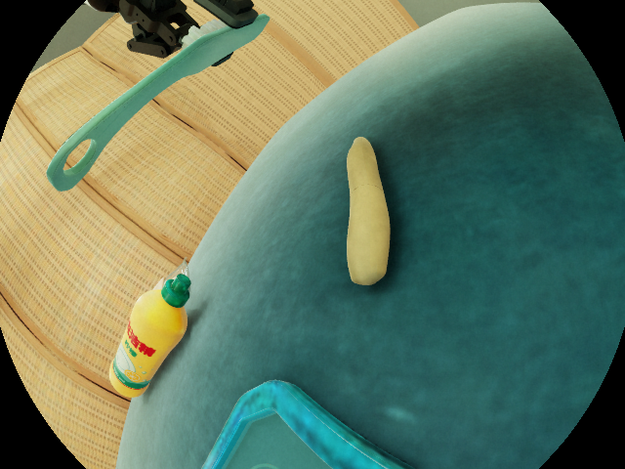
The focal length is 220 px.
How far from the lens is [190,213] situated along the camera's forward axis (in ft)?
2.013

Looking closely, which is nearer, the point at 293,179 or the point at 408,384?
the point at 408,384

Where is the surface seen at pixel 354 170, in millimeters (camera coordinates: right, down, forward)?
(19, -29, 99)

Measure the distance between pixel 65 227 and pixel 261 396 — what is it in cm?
65.9

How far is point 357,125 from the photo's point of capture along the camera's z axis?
181 millimetres

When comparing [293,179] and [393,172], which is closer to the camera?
[393,172]

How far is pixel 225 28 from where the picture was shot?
0.079 meters

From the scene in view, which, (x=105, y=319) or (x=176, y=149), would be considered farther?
(x=176, y=149)

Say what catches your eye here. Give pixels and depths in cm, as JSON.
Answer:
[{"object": "mint green brush", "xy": [212, 39], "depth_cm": 7.5}, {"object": "yellow bottle", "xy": [150, 321], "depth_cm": 15.4}]

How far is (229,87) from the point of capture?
705 mm

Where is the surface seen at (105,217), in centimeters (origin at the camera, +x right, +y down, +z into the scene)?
(-54.5, -4.5, 41.4)

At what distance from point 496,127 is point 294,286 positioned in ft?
0.397

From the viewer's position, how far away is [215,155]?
28.85 inches

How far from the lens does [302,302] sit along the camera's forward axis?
96 millimetres

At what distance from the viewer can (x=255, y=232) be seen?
0.661ft

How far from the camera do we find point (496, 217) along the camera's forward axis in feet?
0.170

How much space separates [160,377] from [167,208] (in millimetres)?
515

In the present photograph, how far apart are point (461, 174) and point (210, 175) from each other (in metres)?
0.770
